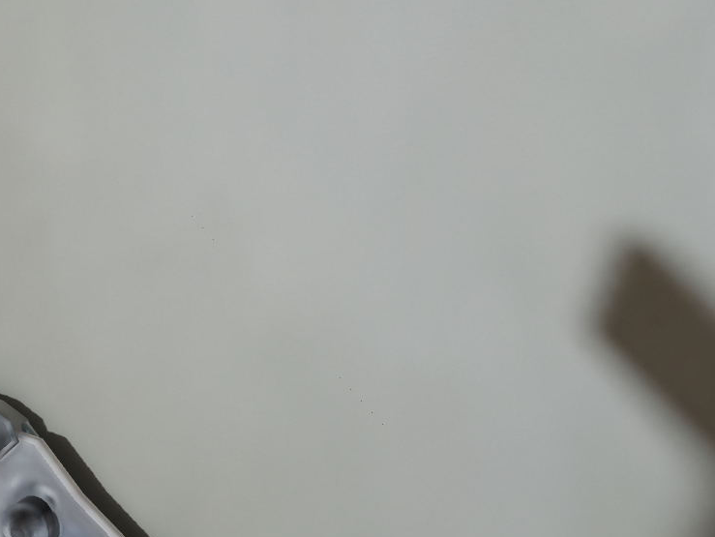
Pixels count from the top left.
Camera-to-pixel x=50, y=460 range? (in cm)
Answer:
25.1 centimeters
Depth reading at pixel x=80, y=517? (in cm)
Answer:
24.7 centimeters
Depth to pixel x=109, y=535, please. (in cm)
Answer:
24.5 centimeters
